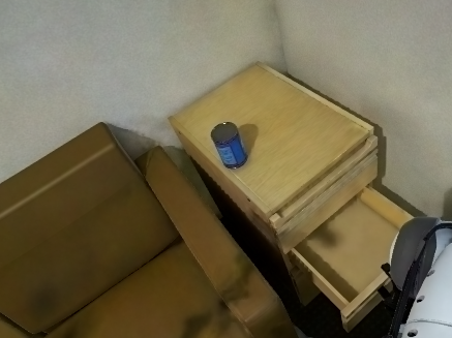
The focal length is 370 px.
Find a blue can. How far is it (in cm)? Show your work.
Position in the image: (229, 137)
Endpoints: (220, 124), (239, 167)
Size in pixels = sqrt((239 - 220)^2 + (167 - 124)^2) = 47 px
Physical size: about 13.2 cm
Distance = focal length * physical size / size in pixels = 370 * 13.2 / 47 = 103.9 cm
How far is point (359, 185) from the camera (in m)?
1.125
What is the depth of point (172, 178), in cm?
113.8
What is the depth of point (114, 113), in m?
1.142
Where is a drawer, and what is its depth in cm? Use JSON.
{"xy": [285, 238], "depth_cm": 102.2}
